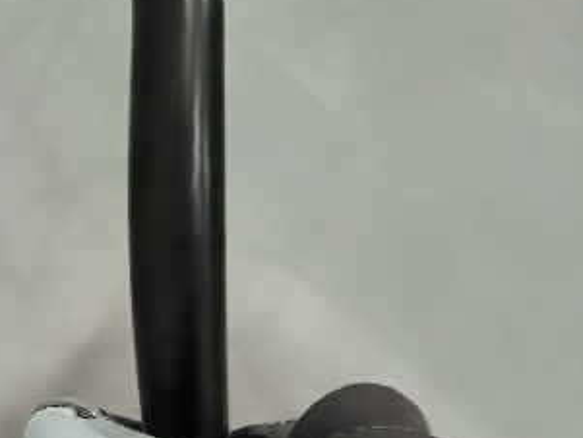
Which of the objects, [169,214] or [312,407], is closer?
[312,407]

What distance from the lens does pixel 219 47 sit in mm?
92

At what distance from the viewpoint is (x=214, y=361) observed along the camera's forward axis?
0.097m

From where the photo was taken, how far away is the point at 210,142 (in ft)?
0.298

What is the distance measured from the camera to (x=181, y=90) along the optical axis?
0.086 m

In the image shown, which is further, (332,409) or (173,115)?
(173,115)

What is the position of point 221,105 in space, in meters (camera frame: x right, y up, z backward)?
(-0.015, 0.024, -0.094)

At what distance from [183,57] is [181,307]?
52 mm

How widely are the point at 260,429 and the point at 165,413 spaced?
3.2 centimetres

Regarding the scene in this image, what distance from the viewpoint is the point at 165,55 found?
0.277ft

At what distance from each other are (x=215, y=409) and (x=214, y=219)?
1.78 inches

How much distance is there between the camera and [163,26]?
0.084 m

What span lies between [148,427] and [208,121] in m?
0.073

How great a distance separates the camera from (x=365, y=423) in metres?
0.061

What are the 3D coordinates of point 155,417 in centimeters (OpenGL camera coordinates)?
(-2.9, -4.7, -9.5)

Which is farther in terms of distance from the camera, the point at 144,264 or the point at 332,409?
the point at 144,264

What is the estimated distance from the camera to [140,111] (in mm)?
87
